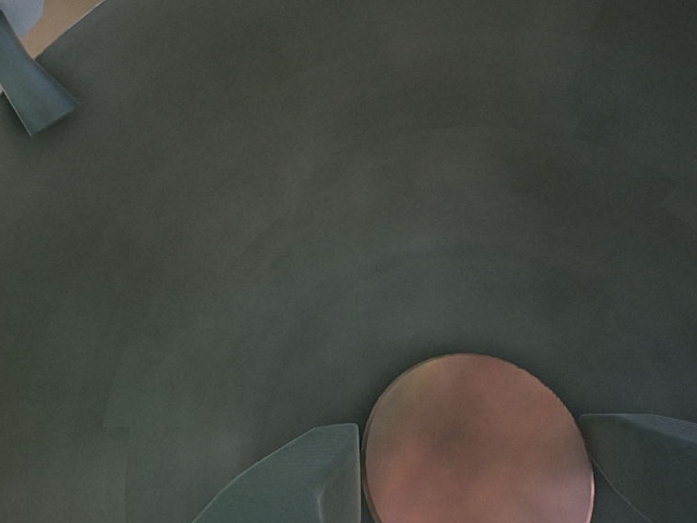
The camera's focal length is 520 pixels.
- the depth at the spot at pixel (326,273) (centimetres)? Digits only.
= 17.1
- I need to know if the spot at pixel (491,112) is closer than 11 centimetres to the camera.
= Nope.
- Is the spot at pixel (421,205) nearer to the camera than the spot at pixel (541,401), or the other way round?
= spot at pixel (541,401)
- How far off is the spot at pixel (638,69) from whoever took this picture (centimetres)? Digits only.
= 13.3
